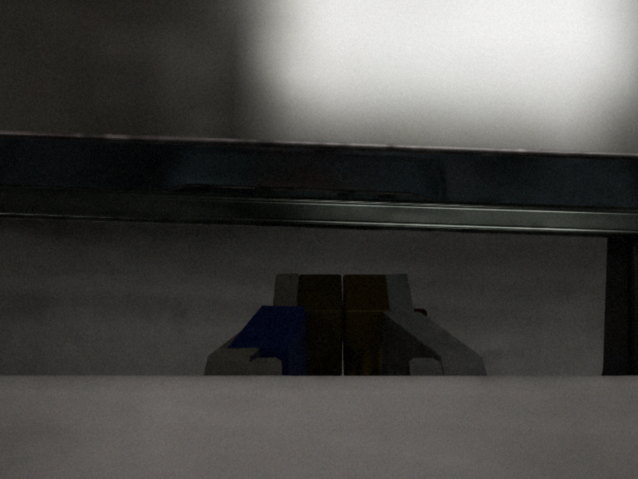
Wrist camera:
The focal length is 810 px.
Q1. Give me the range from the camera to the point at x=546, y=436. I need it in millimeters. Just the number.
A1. 120

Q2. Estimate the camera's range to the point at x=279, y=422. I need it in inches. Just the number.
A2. 4.8

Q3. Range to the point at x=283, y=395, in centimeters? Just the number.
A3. 12.8

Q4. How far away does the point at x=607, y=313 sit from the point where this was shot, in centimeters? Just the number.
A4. 18.2

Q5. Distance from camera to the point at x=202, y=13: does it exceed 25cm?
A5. nope

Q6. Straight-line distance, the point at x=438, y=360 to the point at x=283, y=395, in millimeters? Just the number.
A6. 35

